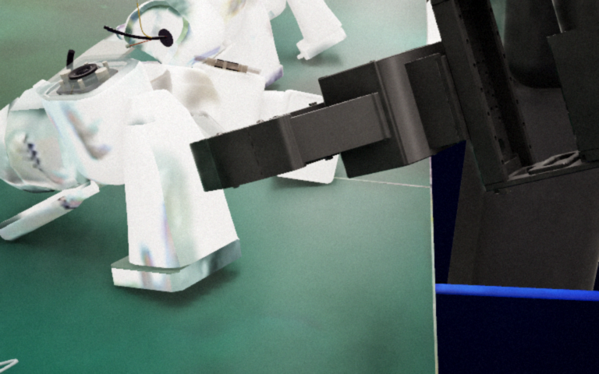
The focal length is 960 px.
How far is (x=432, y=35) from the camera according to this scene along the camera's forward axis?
70.84 inches

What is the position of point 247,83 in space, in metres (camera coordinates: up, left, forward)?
(0.096, 0.048, 0.891)

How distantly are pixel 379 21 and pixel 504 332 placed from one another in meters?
0.87

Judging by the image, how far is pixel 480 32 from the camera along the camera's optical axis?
48.6 cm

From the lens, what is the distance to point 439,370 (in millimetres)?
820

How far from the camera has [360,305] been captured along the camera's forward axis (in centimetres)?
66.4

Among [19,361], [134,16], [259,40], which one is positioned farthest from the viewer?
[259,40]

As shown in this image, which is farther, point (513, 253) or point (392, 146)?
point (513, 253)

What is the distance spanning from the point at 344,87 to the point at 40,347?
25.8 cm

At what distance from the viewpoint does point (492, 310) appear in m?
0.80

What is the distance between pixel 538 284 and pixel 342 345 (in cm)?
51.2

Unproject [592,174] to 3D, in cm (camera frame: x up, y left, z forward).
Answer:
(1.3, -31.1, 101.9)

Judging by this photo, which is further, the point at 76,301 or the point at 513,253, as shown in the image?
the point at 513,253

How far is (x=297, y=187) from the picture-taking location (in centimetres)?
86.3

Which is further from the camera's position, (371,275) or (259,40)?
(259,40)

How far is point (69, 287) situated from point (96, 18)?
0.89 meters

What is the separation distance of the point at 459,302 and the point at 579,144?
38.1cm

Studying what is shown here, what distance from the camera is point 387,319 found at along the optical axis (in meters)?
0.65

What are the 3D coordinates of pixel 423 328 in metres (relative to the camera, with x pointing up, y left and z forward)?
(-0.094, -0.083, 0.639)

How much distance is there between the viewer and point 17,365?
0.57m

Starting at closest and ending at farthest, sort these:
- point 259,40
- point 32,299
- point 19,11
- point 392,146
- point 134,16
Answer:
point 392,146 < point 32,299 < point 134,16 < point 259,40 < point 19,11

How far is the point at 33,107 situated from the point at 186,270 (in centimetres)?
16.3

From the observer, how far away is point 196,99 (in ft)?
2.82
